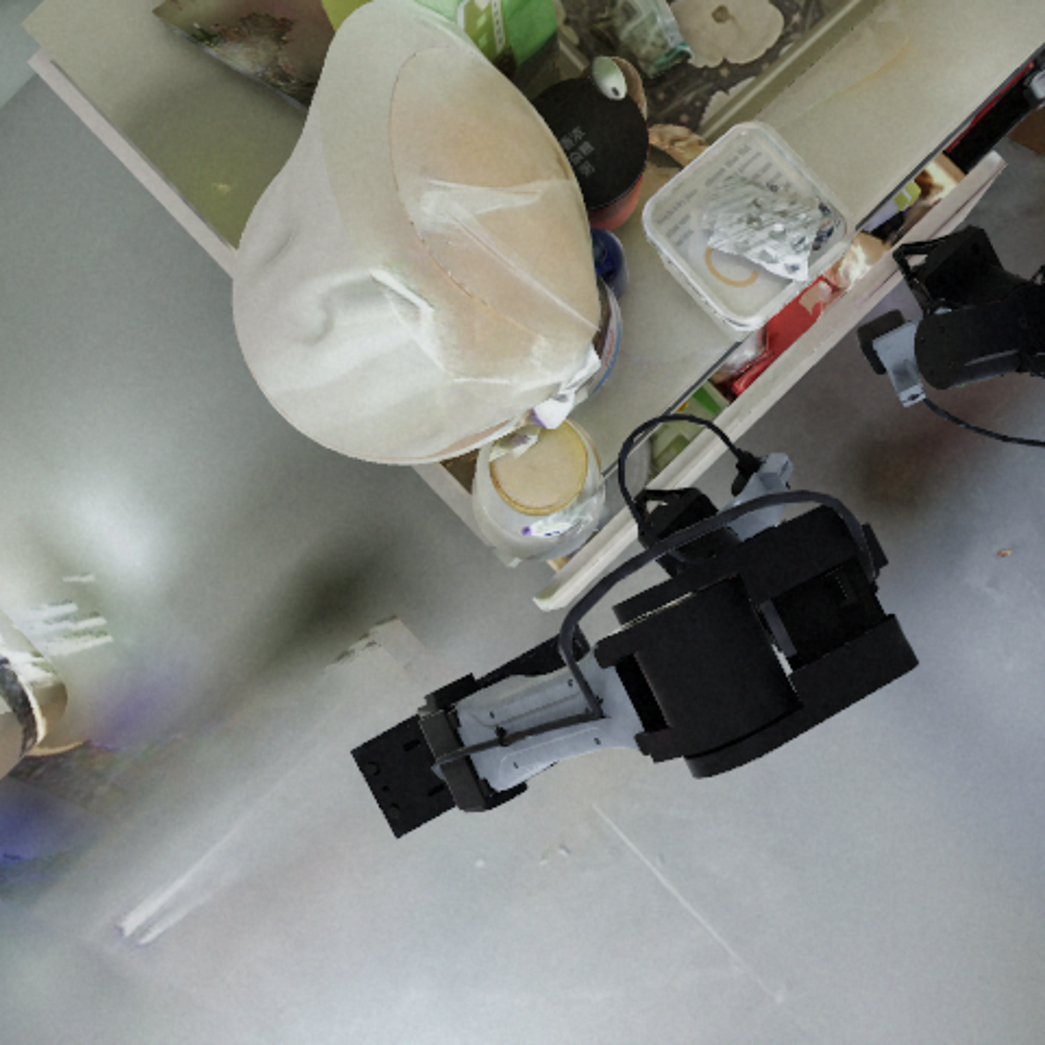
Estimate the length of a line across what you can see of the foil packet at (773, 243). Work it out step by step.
True size: about 6.7 cm
Endpoints: (714, 226), (807, 254)
Apparent size = sqrt((807 - 714)^2 + (254 - 226)^2) = 97 px
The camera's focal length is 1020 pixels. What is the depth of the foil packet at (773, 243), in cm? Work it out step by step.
Distance from the camera = focal length * true size / apparent size = 1020 * 6.7 / 97 = 70.5 cm
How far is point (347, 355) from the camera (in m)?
0.642
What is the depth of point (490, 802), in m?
0.680
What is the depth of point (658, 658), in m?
0.469
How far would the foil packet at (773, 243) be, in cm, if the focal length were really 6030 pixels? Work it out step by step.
Distance from the camera = focal length * true size / apparent size = 6030 * 6.7 / 97 = 416.5 cm
